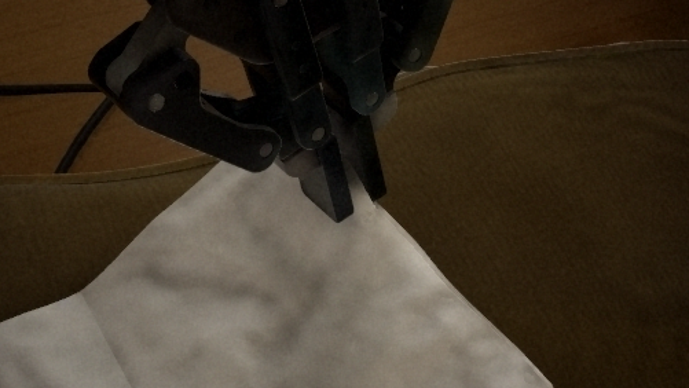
By my estimate, the spot at pixel (81, 164) is 135.2 centimeters from the camera.
By my estimate, the spot at pixel (91, 97) is 142.3 centimeters from the camera.
By my estimate, the spot at pixel (429, 146) is 63.5 centimeters from the camera.
By my estimate, the spot at pixel (655, 123) is 67.1 centimeters from the camera.
By my estimate, the spot at pixel (416, 227) is 60.2 centimeters from the camera.
By my estimate, the spot at pixel (178, 62) is 40.8 centimeters from the camera.
